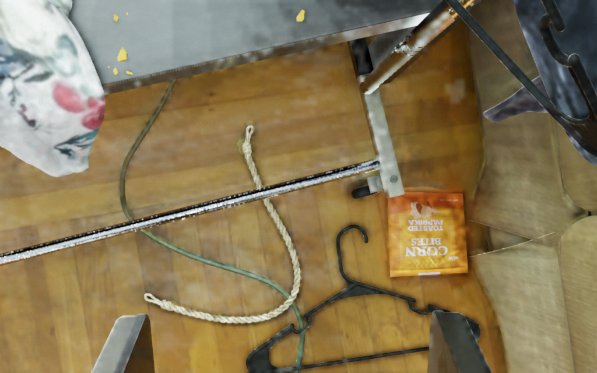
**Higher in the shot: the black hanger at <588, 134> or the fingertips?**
the black hanger at <588, 134>

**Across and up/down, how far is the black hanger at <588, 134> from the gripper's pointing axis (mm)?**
right: 221 millimeters, then down: 51 millimeters

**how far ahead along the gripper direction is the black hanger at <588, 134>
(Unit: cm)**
35.3 centimeters

